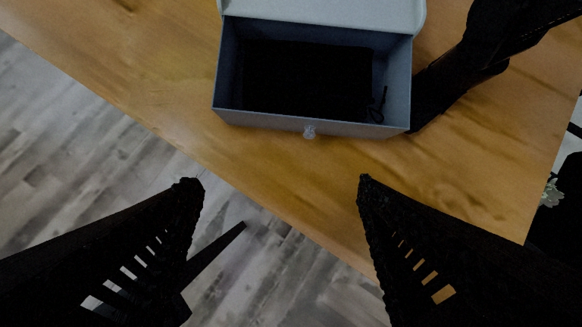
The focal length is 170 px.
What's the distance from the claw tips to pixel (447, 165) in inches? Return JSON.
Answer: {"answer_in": 11.5}
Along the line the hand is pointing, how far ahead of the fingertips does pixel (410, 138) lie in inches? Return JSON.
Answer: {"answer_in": 6.1}
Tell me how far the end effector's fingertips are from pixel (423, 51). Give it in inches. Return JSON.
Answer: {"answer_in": 14.3}
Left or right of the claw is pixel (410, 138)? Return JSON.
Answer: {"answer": "right"}
